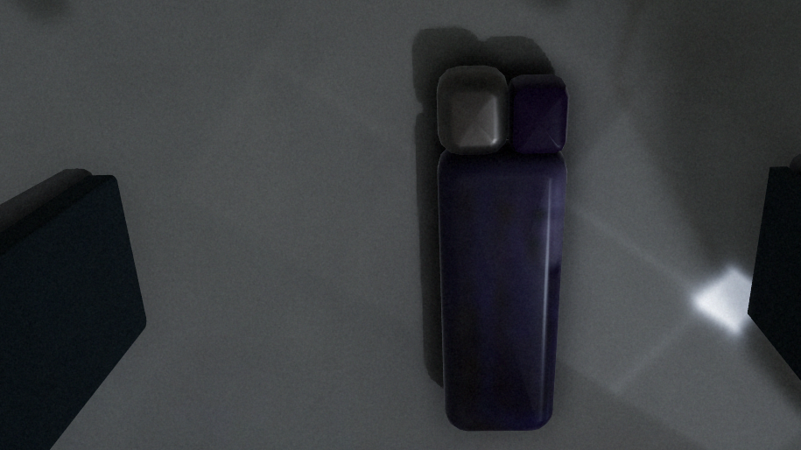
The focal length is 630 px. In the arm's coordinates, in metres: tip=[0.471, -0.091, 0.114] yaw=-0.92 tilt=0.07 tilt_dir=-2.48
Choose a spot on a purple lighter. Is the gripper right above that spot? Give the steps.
Purple lighter: at (505, 210)
Spot straight below the gripper: (441, 144)
Error right in the picture ≈ 0.011 m
Error up in the picture ≈ -0.012 m
Picture right, in the arm's axes = (cos(yaw), sin(yaw)) = (cos(-0.92), sin(-0.92)) = (0.606, -0.796)
Picture up, in the arm's axes = (-sin(yaw), cos(yaw)) = (0.796, 0.606)
Move = error right × picture right + error up × picture up = 0.011 × (0.606, -0.796) + (-0.012) × (0.796, 0.606) = (-0.003, -0.016) m
Target = tip + move = (0.471, -0.091) + (-0.003, -0.016) = (0.468, -0.107) m
Distance to move = √((-0.003)² + (-0.016)²) = 0.016 m
Lined up (within 0.02 m)? 0.016 < 0.02, so yes
